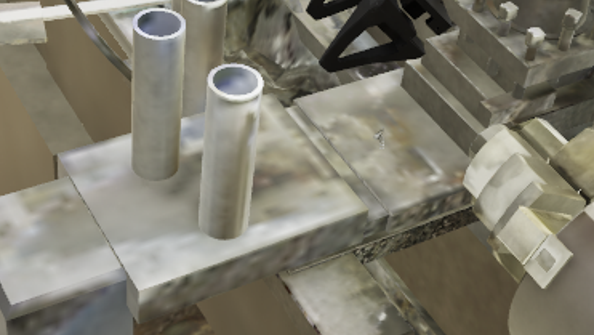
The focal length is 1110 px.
Query: Taking the tube at (237, 140) as the reference, how far behind it is the spot at (489, 119) in depth? Reply in plain English.
Result: Along the optical axis, the spot at (489, 119) is offset behind the tube at (237, 140) by 14.2 cm.
Query: Work out how far the spot at (501, 185) is from the camera's viewpoint. Reply in plain English.
Result: The camera sees the spot at (501, 185) at a depth of 92.2 cm.
Query: Camera distance of the spot at (375, 0)? Reply in plain English.
Result: Measured from the camera, the spot at (375, 0) is 82.7 cm away.
Query: What is the distance between the spot at (445, 177) and the tube at (237, 140), measured point to point? Reply in plain English.
Result: distance from the spot at (445, 177) to the tube at (237, 140) is roughly 28.5 cm
Query: Check whether the distance from the camera to the spot at (325, 270) is below 60 cm. True or false?
Result: false
Query: Along the viewing direction, how far away is the spot at (445, 177)? Reply in plain English.
Result: In this image, the depth of the spot at (445, 177) is roughly 112.7 cm.
Query: Does the spot at (333, 306) fall at a range of less than 40 cm from the camera? True or false?
Result: false
